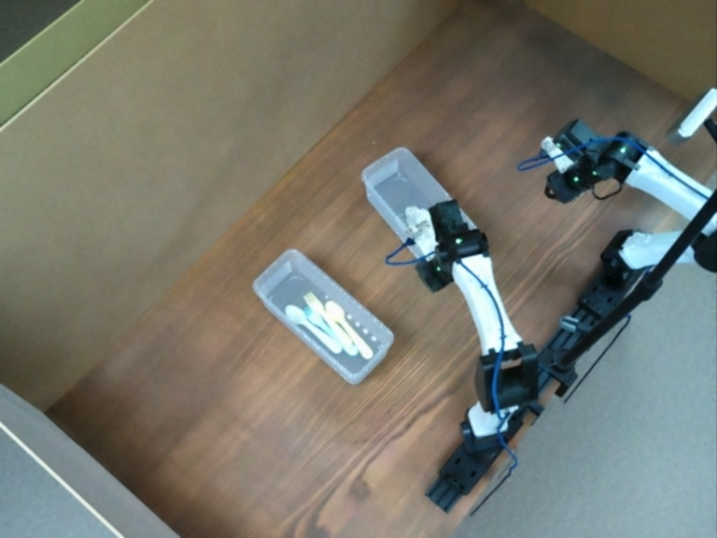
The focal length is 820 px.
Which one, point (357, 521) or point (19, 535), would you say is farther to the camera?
point (19, 535)

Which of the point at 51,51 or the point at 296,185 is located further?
the point at 296,185

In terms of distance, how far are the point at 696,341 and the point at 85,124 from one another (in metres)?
2.046

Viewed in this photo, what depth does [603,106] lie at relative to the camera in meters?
2.083

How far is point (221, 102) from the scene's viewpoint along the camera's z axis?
1.576 metres

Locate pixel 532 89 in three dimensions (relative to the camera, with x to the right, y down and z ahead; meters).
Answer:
(0.447, -0.461, 2.107)

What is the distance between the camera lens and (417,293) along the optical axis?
73.94 inches

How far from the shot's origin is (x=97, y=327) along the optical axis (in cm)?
171.4

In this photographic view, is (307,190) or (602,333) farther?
(307,190)

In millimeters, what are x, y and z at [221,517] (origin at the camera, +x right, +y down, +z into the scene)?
(-279, 508, 1679)

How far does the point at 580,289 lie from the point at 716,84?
2.035 ft

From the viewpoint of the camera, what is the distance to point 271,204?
1976 millimetres

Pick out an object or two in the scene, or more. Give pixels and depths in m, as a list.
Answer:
- clear plastic container (404, 184): 1.993 m
- white spoon (298, 318): 1.849 m
- yellow fork (346, 340): 1.813 m
- yellow spoon (330, 308): 1.856 m

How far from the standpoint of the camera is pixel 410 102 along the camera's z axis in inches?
82.44

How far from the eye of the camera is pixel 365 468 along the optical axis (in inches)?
67.62

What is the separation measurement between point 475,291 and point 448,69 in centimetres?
95.0

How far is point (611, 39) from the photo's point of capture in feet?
6.917

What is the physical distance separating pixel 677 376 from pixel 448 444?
1.147 meters
